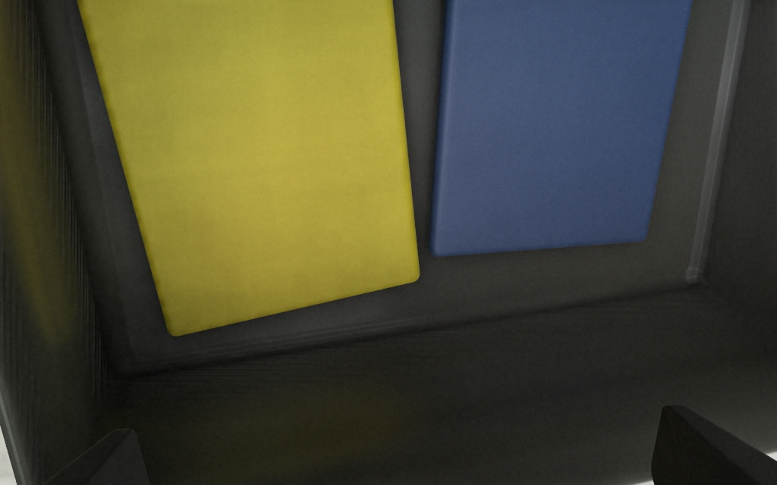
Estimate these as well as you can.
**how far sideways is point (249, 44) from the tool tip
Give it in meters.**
left by 0.031 metres

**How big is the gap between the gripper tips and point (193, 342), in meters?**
roughly 0.104 metres

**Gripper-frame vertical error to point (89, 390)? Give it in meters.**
down by 0.033 metres

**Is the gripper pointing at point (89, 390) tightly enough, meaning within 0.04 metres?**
no

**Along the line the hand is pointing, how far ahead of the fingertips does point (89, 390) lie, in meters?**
roughly 0.053 metres

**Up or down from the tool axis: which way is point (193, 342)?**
down

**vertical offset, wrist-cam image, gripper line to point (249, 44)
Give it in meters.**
up by 0.040 metres

